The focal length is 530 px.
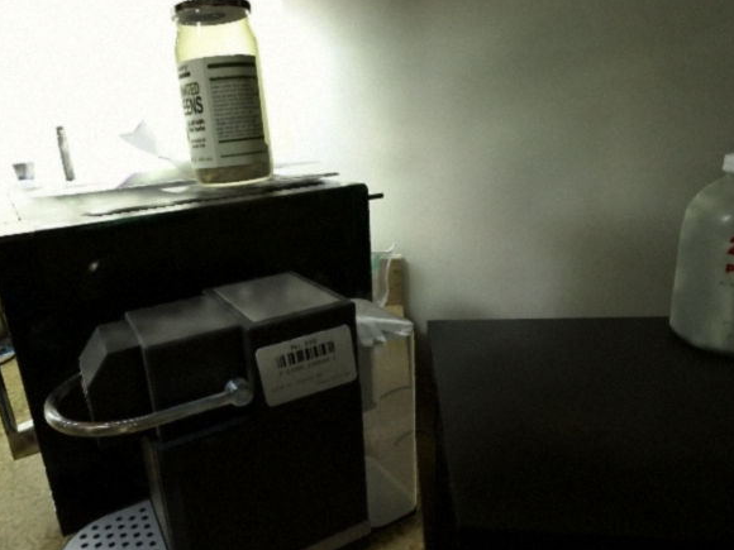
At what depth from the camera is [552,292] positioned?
3.501 ft

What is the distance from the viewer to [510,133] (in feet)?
3.230

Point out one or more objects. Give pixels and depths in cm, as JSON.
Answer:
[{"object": "glass jar", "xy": [233, 75], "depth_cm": 53.1}, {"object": "coffee machine", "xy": [266, 387], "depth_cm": 36.8}]

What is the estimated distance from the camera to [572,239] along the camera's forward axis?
103.6 cm

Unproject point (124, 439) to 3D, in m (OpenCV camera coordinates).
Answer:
(-0.167, 0.113, 0.346)

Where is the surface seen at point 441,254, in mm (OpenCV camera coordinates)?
(137, -37, 1052)

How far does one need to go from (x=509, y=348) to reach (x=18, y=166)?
2.852 feet

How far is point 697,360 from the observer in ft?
2.766

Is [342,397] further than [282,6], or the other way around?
[282,6]

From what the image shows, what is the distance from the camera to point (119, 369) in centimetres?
33.5

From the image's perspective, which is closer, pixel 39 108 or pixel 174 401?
pixel 174 401

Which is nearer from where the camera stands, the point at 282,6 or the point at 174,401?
the point at 174,401

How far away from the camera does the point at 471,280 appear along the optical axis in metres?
1.065

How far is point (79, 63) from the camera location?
966 mm

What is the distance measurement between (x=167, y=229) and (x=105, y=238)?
0.051 metres

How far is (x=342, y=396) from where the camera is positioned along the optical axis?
1.344ft

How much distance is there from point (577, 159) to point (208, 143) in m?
0.706

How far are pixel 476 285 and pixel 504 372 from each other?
0.275 metres
